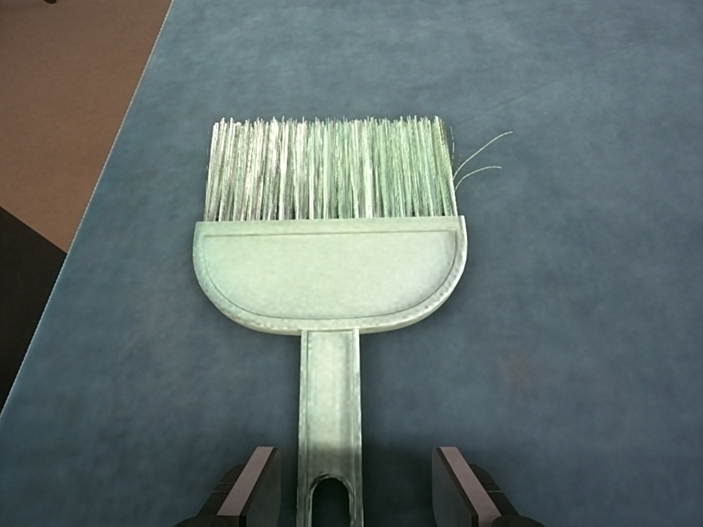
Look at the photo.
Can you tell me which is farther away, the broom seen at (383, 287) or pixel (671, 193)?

pixel (671, 193)

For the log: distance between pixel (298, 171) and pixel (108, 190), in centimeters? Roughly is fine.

about 9 centimeters

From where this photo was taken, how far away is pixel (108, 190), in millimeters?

about 183 millimeters

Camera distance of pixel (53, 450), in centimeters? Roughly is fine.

about 13 centimeters

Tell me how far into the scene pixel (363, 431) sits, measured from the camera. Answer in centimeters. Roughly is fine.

about 13 centimeters

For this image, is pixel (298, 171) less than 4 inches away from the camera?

no

